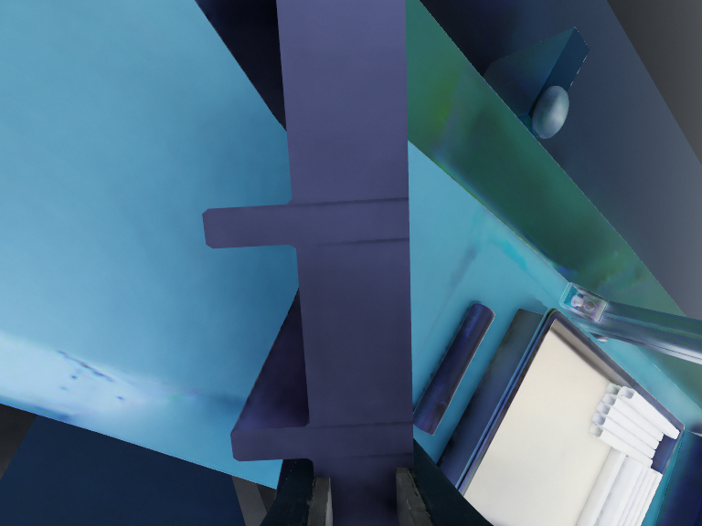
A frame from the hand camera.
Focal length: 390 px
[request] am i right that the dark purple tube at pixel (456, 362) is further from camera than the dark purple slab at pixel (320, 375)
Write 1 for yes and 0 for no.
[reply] 1
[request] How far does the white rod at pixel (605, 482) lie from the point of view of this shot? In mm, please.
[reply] 673 mm.
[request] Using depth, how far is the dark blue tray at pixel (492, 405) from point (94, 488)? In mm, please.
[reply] 1166 mm.
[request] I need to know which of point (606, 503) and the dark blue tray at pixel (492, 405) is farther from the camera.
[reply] Point (606, 503).
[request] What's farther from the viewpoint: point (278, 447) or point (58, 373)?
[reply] Point (58, 373).
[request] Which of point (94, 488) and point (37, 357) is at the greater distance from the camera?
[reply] Point (94, 488).
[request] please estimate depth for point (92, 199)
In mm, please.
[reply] 319 mm.
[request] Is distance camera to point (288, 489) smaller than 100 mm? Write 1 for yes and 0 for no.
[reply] 1
